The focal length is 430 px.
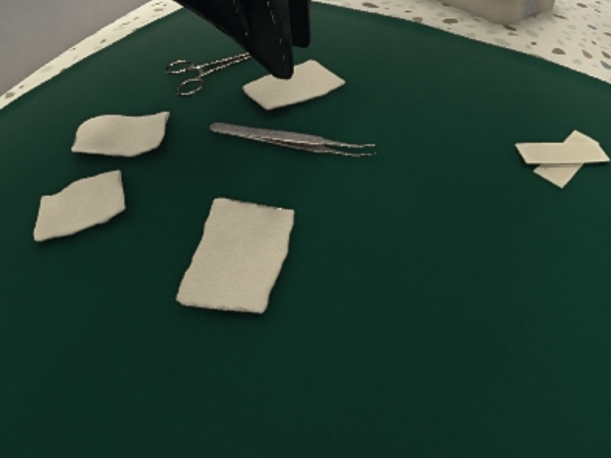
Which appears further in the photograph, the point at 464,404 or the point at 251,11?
the point at 251,11

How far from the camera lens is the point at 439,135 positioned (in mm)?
282

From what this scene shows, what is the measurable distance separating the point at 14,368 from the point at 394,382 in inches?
7.46

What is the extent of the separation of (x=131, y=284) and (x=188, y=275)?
0.114ft

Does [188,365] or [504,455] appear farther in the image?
[188,365]

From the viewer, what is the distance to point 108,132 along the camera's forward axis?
30.1 cm

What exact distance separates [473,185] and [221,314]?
164 mm

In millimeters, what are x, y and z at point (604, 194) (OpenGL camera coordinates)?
(195, 18, -233)

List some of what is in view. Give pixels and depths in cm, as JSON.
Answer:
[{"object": "silver instrument", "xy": [314, 145], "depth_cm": 27.3}, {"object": "white strip", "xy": [585, 152], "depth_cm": 25.6}, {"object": "beige-grey tray", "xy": [495, 0], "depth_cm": 39.8}]

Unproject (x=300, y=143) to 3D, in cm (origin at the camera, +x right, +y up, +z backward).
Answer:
(-0.3, 5.7, -28.2)

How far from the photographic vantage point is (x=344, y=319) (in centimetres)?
19.7

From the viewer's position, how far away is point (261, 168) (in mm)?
271

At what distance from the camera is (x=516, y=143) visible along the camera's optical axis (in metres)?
0.272

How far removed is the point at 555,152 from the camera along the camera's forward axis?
0.258 meters

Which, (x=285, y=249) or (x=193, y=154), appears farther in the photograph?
(x=193, y=154)

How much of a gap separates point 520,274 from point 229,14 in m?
0.213

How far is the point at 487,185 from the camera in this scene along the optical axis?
0.247 metres

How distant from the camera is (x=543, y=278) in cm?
20.0
